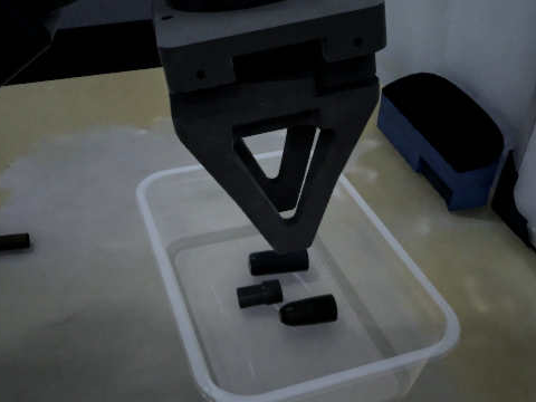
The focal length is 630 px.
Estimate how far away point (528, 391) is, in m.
0.306
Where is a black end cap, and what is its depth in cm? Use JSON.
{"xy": [246, 298], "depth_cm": 33.8}
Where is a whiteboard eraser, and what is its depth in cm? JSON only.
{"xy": [414, 102], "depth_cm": 46.2}
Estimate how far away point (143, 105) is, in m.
0.538
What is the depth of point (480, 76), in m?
0.444
